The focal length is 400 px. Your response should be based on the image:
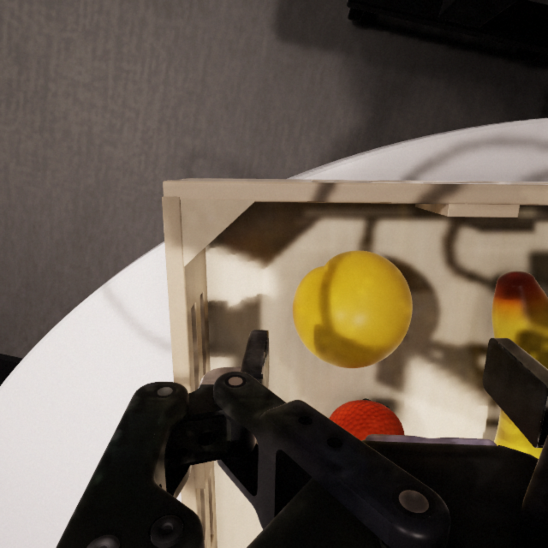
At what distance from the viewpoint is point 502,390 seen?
14.2 centimetres

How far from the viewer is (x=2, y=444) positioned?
0.280 m

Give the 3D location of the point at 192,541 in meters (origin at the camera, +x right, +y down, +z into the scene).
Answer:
(-0.013, 0.043, 0.064)

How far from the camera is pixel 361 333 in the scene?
0.602 ft

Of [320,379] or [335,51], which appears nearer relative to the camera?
[320,379]

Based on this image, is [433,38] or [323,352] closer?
[323,352]

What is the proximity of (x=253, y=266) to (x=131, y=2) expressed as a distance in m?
0.914

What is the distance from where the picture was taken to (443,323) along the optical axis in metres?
0.239

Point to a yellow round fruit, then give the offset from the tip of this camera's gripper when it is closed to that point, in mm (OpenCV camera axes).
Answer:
(375,299), offset (6, -17, 15)

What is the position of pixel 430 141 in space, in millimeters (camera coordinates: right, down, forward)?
(85, -72, 218)

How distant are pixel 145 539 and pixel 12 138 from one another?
113.9 cm

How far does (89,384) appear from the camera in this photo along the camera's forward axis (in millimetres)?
265

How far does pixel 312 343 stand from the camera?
19.8cm

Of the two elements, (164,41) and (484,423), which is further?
(164,41)

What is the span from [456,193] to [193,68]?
34.67 inches

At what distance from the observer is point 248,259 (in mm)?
234

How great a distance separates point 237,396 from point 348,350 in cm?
9.5

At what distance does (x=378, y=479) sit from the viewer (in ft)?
0.236
